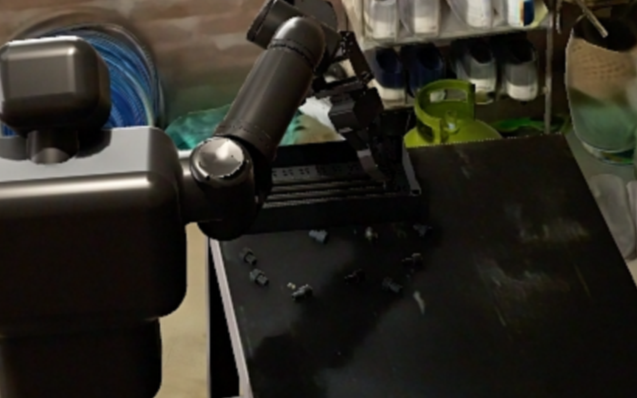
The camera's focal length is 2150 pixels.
### How far from the camera would you say the tall basket located at 600,66 is? Reply in plain English.
4.82 meters, roughly.

### Is the spot at pixel 410,36 or is the black open tray located at 378,207 the farther one from the camera? Reply in plain English.
The spot at pixel 410,36 is more distant.

### Pick the farther one: the spot at pixel 597,247 or the spot at pixel 165,213. Reply in plain English.
It would be the spot at pixel 597,247.

